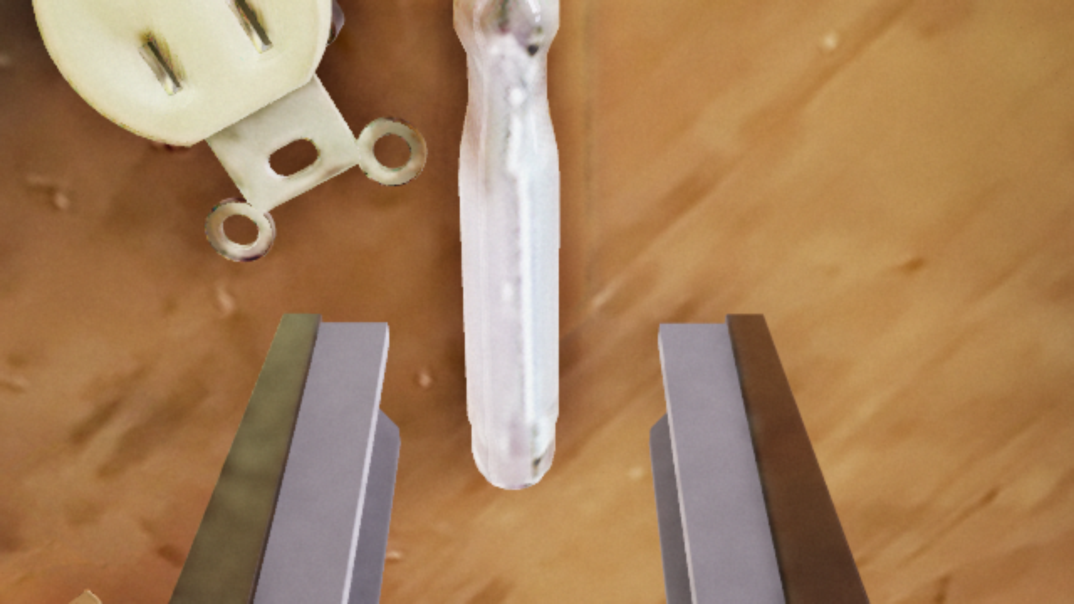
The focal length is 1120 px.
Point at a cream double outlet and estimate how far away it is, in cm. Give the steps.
Pixel: (155, 84)
Edges: (147, 138), (342, 13)
Size in the image = √((342 − 147)² + (138 − 13)²) = 232 px
Physical size ≈ 2.9 cm
Depth = focal length × physical size ÷ size in the image = 1120 × 2.9 ÷ 232 = 14.0 cm
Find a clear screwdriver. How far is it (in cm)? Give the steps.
Pixel: (522, 205)
Edges: (461, 244), (558, 244)
Size in the image = 558 − 461 = 97 px
Physical size ≈ 1.4 cm
Depth = focal length × physical size ÷ size in the image = 1120 × 1.4 ÷ 97 = 16.2 cm
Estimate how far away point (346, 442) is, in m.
0.111
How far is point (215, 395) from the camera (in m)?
0.178
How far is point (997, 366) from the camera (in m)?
0.175
